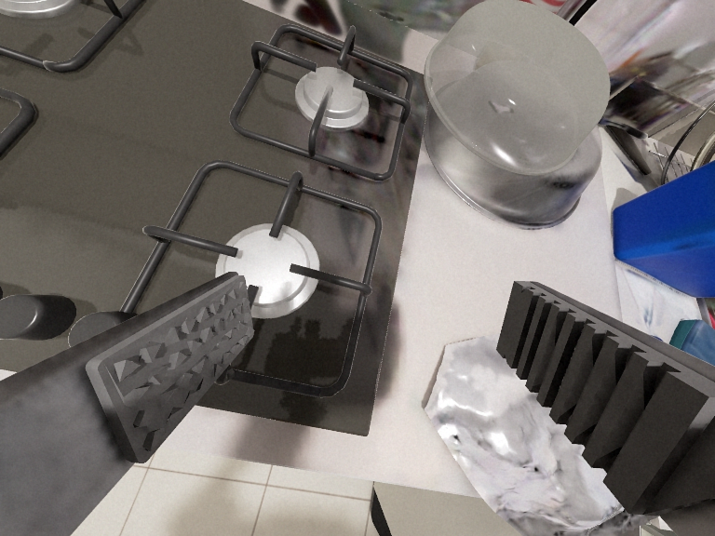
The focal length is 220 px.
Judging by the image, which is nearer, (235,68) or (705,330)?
(235,68)

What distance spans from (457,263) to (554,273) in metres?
0.143

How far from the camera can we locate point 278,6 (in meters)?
0.313

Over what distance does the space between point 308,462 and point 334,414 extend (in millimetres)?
45

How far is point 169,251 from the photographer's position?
0.192 metres

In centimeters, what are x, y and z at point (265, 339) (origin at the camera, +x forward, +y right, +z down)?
(18.8, -8.0, 6.2)

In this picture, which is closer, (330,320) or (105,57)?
(330,320)

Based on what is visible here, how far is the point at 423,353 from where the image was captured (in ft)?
0.736

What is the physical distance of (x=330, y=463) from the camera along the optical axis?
0.606 feet

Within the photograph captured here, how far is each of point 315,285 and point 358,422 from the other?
126mm

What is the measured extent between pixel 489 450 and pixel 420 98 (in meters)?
0.417

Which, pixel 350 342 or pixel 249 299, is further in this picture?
pixel 350 342

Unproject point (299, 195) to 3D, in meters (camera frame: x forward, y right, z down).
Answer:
(0.230, -0.062, -0.077)

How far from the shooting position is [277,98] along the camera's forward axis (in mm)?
257

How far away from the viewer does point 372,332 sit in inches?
8.16

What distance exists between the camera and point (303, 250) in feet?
0.654

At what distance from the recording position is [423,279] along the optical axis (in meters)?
0.246
